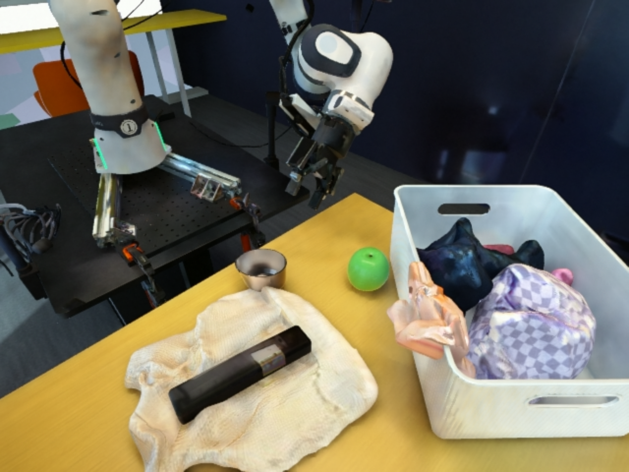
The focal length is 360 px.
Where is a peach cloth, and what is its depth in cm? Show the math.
Position in the image: (421, 332)
Edges: (407, 348), (458, 307)
Size in the image = sqrt((458 - 407)^2 + (348 - 307)^2) = 65 px
Physical size: about 7.9 cm
Depth = focal length * physical size / size in the image = 360 * 7.9 / 65 = 43.8 cm
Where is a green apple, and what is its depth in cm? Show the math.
Position in the image: (362, 265)
Edges: (368, 247), (368, 290)
Size in the image = 290 - 247 = 43 px
Physical size: about 8.0 cm
Depth = focal length * physical size / size in the image = 360 * 8.0 / 43 = 67.0 cm
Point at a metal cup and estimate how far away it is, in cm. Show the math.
Position in the image: (271, 268)
Edges: (260, 249), (260, 292)
Size in the image = 292 - 249 = 43 px
Physical size: about 8.3 cm
Depth = focal length * physical size / size in the image = 360 * 8.3 / 43 = 69.5 cm
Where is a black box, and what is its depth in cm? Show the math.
Position in the image: (263, 363)
Edges: (174, 409), (305, 333)
Size in the image = sqrt((305 - 174)^2 + (409 - 333)^2) = 151 px
Physical size: about 20.5 cm
Depth = focal length * physical size / size in the image = 360 * 20.5 / 151 = 48.9 cm
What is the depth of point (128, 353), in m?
0.585
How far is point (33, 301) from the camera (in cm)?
161.3
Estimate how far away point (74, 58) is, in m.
0.728
